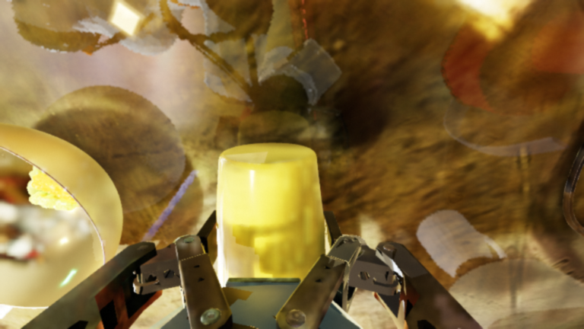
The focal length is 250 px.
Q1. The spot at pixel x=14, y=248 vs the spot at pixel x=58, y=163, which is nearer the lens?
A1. the spot at pixel x=58, y=163

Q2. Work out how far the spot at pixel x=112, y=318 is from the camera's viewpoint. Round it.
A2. 10 centimetres

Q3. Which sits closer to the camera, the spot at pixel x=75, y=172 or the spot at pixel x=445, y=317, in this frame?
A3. the spot at pixel x=445, y=317

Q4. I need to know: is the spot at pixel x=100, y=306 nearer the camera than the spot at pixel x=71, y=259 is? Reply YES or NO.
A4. YES

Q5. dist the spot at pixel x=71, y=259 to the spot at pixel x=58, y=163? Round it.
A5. 10 centimetres

